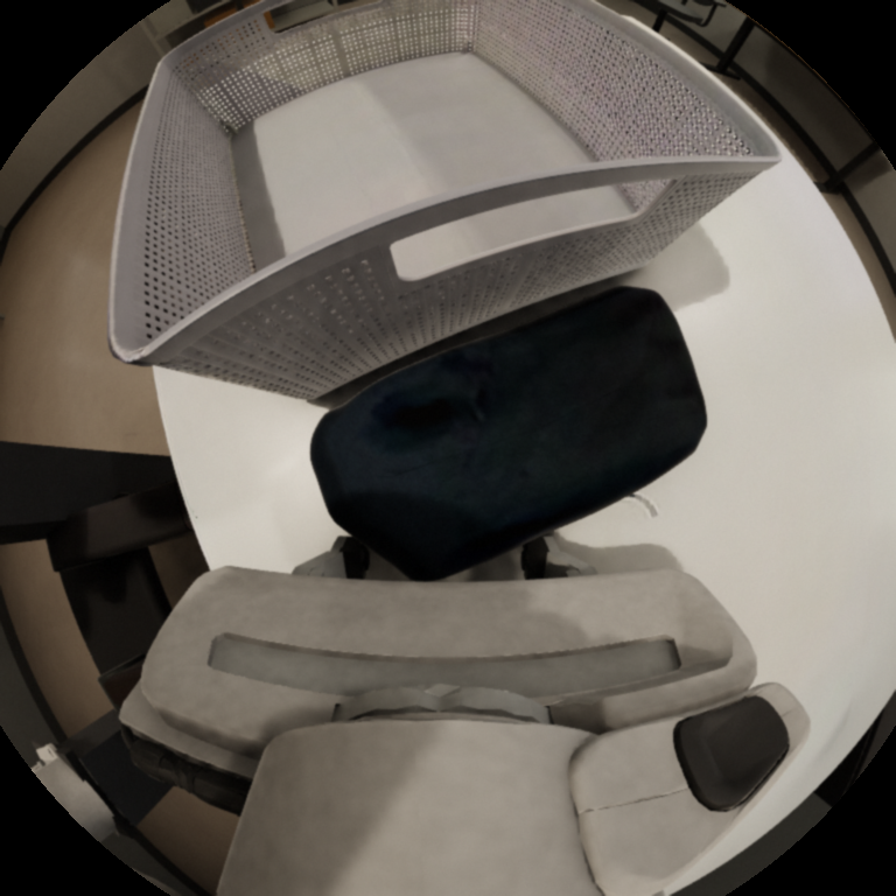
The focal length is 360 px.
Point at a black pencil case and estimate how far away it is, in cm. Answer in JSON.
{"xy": [400, 463], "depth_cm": 13.4}
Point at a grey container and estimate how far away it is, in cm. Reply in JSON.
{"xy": [467, 223], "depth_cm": 19.6}
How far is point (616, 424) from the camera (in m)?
0.14
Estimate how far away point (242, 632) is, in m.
0.09
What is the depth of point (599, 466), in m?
0.14
